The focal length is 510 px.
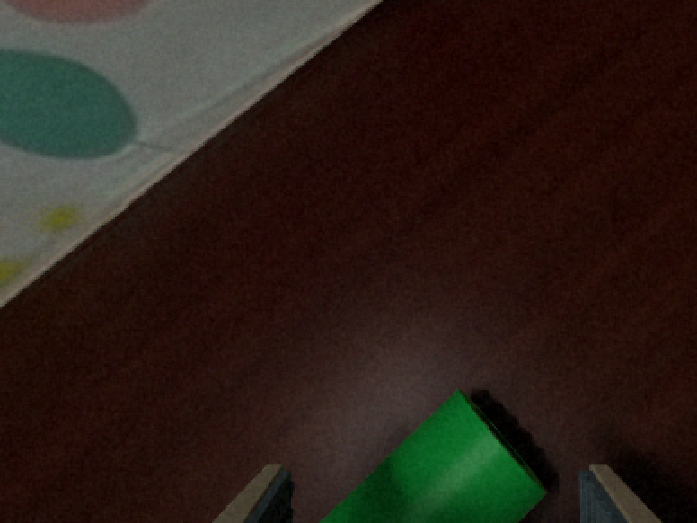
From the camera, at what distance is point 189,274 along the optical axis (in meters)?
0.259

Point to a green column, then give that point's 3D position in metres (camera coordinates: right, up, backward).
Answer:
(484, 487), at (0.040, -0.065, -0.150)

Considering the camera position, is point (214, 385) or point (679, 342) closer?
point (679, 342)

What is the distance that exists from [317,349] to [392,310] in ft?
0.117

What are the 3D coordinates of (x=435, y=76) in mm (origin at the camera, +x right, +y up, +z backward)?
(44, 94, -248)

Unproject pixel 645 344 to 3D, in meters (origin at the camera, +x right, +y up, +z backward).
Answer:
(0.112, -0.031, -0.179)

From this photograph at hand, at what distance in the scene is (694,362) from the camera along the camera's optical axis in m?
0.172

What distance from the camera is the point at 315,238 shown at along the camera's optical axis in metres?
0.242

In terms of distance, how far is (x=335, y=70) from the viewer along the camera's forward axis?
0.270 meters

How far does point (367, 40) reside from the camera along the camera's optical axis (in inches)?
10.63

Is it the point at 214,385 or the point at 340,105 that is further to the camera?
the point at 340,105

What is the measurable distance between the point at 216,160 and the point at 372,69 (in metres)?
0.094

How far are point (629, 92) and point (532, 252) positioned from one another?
3.54 inches

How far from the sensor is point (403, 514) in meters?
0.155

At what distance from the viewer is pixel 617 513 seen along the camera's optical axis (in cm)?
9.9

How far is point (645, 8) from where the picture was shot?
0.722 feet

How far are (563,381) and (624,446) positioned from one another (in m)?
0.029

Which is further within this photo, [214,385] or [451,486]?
[214,385]
